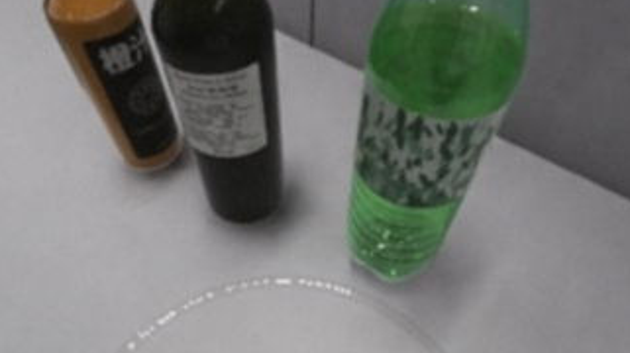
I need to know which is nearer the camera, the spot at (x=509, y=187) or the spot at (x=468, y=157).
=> The spot at (x=468, y=157)
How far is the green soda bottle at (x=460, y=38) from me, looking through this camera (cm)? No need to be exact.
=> 15 cm
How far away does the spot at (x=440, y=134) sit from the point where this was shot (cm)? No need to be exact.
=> 17 cm
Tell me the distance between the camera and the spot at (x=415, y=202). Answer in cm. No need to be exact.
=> 21 cm
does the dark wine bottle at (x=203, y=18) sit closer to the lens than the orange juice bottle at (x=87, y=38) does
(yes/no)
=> Yes
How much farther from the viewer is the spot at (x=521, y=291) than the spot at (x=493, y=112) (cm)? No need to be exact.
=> 12 cm
